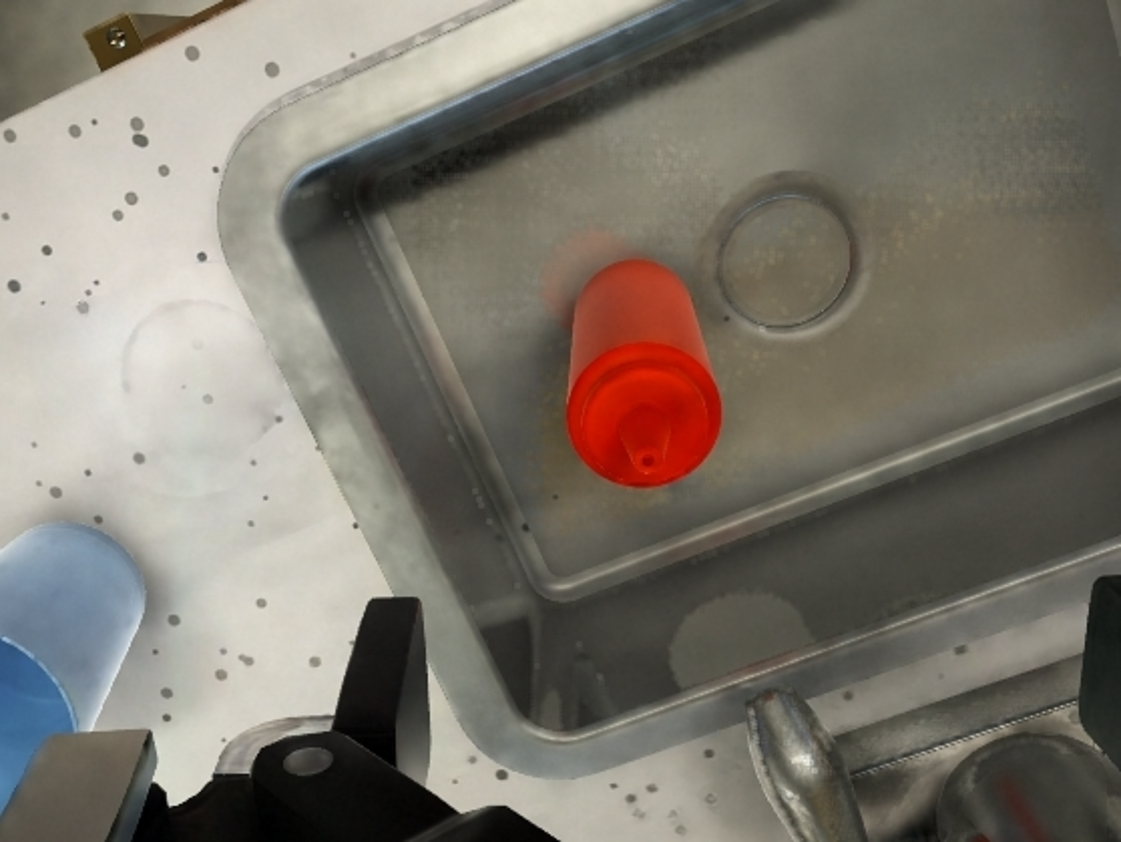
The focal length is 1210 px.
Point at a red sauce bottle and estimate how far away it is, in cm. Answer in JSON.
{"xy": [631, 312], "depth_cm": 28.9}
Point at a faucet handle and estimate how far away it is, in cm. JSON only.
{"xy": [822, 782], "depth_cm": 28.1}
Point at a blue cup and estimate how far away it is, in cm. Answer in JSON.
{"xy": [35, 629], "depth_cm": 24.9}
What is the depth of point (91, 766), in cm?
10.6
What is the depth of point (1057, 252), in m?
0.339
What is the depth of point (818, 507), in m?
0.363
